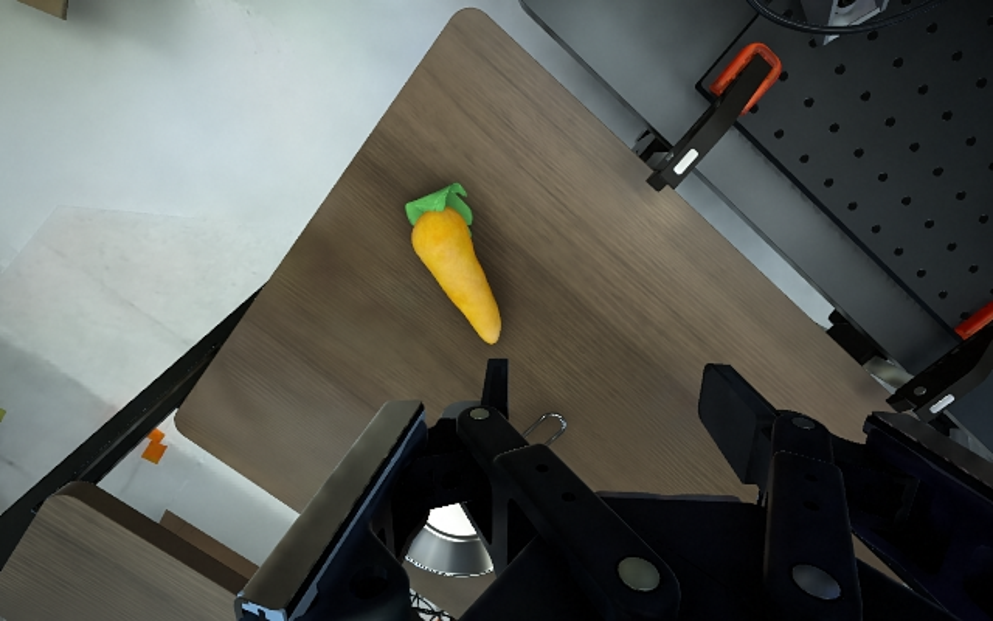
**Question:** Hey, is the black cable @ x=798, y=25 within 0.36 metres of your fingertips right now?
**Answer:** yes

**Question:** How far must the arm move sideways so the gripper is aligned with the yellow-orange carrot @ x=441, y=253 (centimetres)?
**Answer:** Approximately 8.4 centimetres left.

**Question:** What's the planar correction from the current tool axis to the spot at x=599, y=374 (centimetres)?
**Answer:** Shift 4.2 centimetres right and 10.3 centimetres down.

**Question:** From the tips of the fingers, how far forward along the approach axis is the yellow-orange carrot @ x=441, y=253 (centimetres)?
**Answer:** Roughly 17.6 centimetres.

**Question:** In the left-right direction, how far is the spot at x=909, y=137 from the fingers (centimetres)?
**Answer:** For the spot at x=909, y=137: 23.5 centimetres right.

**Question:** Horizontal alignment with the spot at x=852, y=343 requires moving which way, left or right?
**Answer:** I'd say right.

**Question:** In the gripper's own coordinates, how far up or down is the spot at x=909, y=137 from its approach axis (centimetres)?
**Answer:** It's 8.6 centimetres up.

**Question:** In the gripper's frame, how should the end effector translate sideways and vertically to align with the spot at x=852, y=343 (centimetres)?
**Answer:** You'd move 27.4 centimetres right and 8.7 centimetres down.

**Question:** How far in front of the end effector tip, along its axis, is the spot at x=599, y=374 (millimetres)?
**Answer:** 213 millimetres or so.

